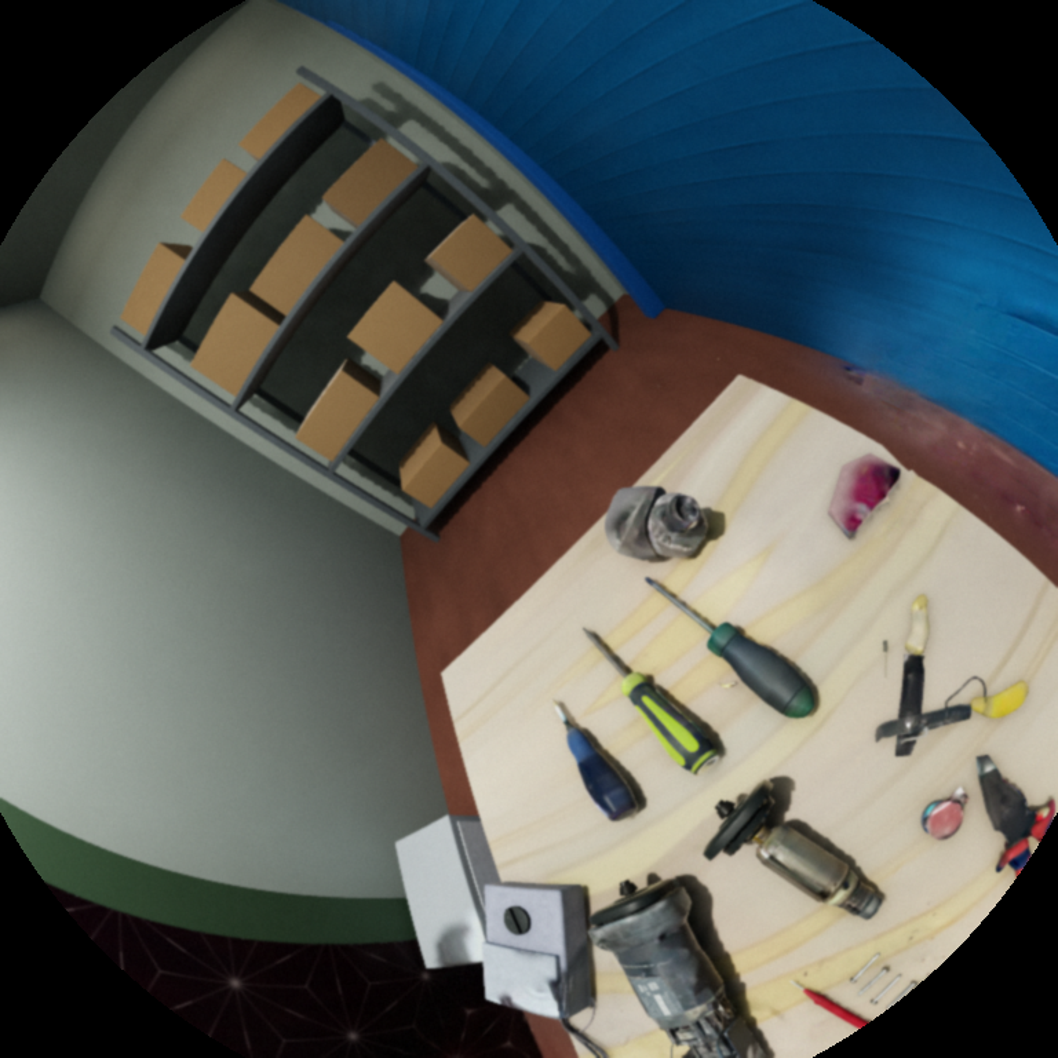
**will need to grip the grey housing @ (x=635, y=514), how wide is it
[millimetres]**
around 77mm

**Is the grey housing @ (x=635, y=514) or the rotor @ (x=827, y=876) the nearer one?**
the rotor

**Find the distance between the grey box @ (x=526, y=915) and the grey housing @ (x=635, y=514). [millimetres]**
around 424mm

